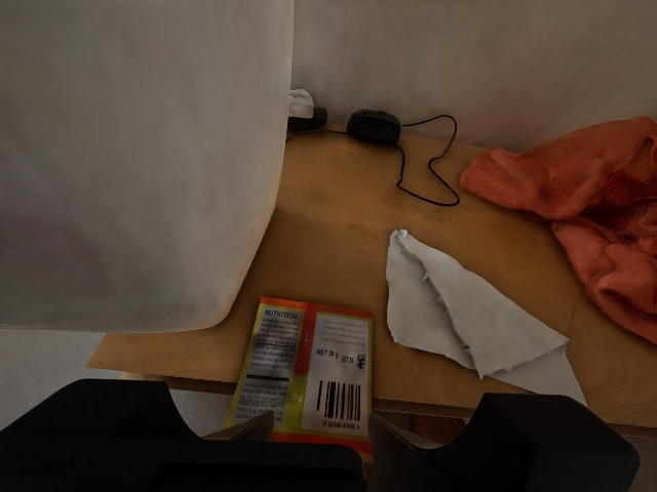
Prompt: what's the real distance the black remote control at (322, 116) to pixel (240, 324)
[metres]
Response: roughly 0.396 m

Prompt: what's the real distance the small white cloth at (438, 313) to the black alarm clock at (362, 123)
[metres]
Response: roughly 0.350 m

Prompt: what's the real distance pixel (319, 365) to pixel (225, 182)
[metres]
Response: roughly 0.169 m

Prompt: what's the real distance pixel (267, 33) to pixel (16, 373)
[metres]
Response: roughly 1.361 m

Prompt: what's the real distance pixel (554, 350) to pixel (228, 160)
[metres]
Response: roughly 0.369 m

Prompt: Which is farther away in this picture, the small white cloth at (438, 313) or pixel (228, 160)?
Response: It would be the small white cloth at (438, 313).

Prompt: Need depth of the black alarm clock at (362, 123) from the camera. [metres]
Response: I'd estimate 0.402 m.

